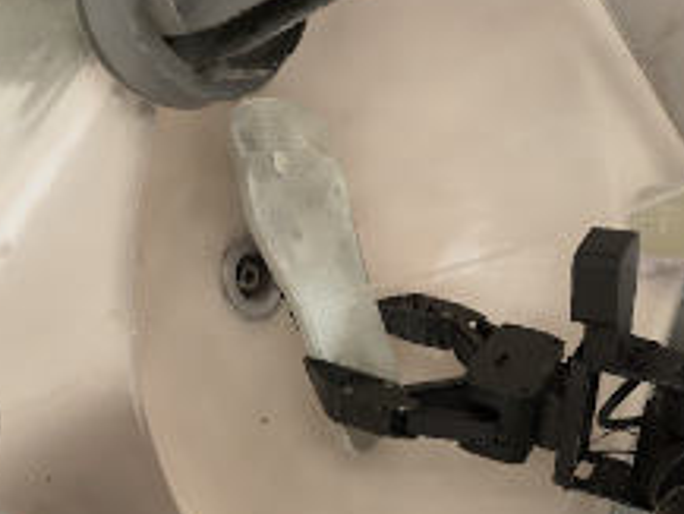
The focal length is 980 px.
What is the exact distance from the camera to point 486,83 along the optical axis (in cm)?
75.2

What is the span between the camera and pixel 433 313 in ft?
2.32

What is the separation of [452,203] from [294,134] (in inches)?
7.51

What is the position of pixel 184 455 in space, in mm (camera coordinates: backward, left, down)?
(-598, 98, 123)

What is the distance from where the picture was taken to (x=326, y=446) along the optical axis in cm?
72.2

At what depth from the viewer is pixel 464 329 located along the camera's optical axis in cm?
69.0

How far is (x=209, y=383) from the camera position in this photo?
66.8 centimetres

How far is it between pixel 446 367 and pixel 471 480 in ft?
0.31

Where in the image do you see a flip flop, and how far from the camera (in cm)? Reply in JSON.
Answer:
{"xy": [275, 200], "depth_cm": 63.0}

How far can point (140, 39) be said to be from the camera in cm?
39.4

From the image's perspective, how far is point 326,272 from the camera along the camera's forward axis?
672mm

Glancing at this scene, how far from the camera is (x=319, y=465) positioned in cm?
70.8

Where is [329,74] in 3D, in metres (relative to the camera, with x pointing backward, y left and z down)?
(-0.717, 0.010, -0.131)
